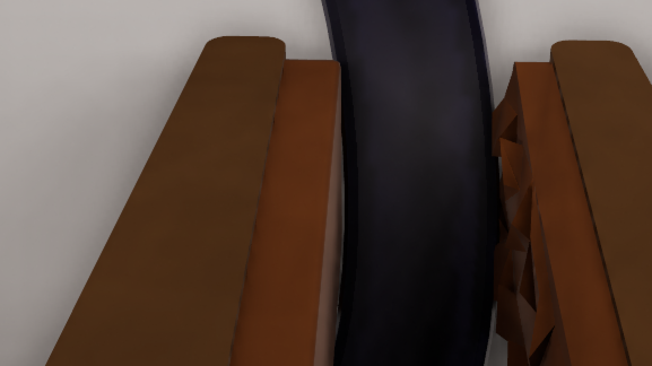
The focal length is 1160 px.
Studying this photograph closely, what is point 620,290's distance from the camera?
0.04 metres

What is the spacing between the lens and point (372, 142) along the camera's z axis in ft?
0.21

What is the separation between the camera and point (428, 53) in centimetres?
6.3

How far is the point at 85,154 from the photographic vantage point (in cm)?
7.3

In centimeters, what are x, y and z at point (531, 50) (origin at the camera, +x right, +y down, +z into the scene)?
(1.3, -0.8, 7.2)

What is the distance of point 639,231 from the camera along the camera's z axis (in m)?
0.05

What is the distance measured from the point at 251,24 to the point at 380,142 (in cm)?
1.5

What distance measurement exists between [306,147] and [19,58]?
27 mm

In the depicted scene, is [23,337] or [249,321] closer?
[249,321]

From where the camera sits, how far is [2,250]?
7.3cm

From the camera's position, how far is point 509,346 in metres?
0.05

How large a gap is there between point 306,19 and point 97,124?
0.048 feet

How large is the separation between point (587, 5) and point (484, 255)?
0.02m

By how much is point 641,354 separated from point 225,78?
0.088 feet

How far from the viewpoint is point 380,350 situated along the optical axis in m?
0.06

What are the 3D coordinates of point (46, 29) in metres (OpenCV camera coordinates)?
(-0.018, -0.010, 0.074)

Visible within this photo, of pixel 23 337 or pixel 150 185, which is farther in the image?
pixel 23 337

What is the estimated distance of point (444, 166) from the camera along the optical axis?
0.06 meters

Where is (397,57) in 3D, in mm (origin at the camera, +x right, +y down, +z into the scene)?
(4, -7, 63)
